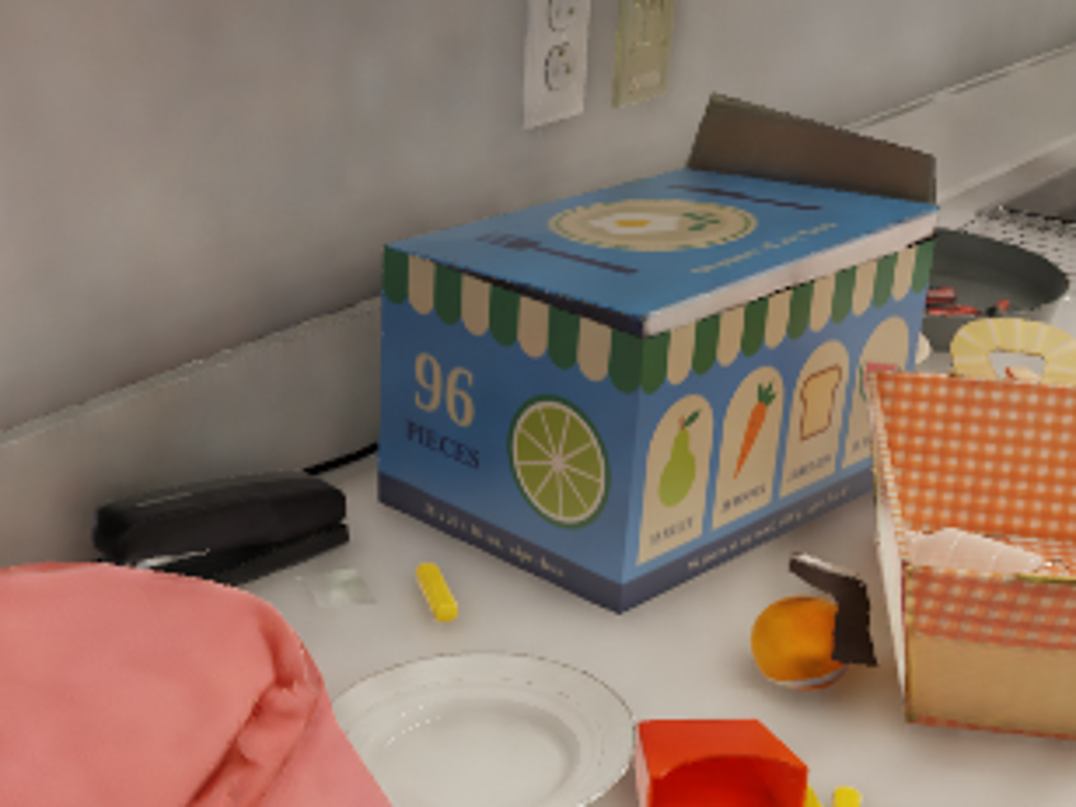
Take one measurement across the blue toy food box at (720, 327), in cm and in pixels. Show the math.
Actual size: about 37.3 cm
Edge pixels: (377, 488), (935, 227)
Size in pixels = sqrt((935 - 377)^2 + (488 - 227)^2) = 616 px
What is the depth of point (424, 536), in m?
1.064
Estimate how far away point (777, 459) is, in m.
1.046
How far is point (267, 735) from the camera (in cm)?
78.7
